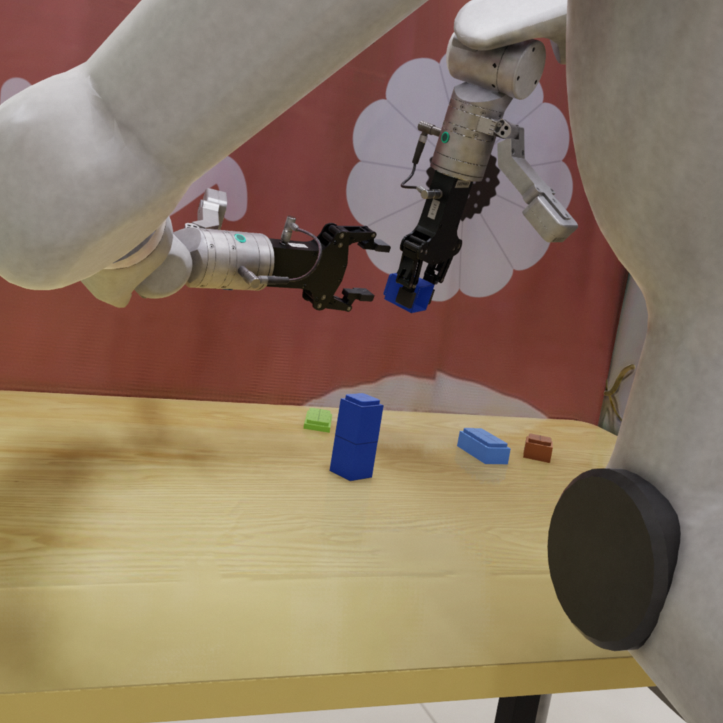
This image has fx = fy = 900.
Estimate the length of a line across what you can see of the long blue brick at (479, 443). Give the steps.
Physical size ≈ 7.0 cm
Edges: (459, 432), (508, 460)
Size in pixels = sqrt((508 - 459)^2 + (460 - 432)^2) = 56 px
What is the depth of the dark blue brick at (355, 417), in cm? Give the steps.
Physical size ≈ 4.4 cm
Edges: (338, 415), (380, 422)
Size in pixels = sqrt((380 - 338)^2 + (422 - 415)^2) = 43 px
Depth = focal length * physical size / size in pixels = 900 * 4.4 / 43 = 92.1 cm
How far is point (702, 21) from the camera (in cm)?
41.9
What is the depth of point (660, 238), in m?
0.49
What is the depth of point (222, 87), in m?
0.44
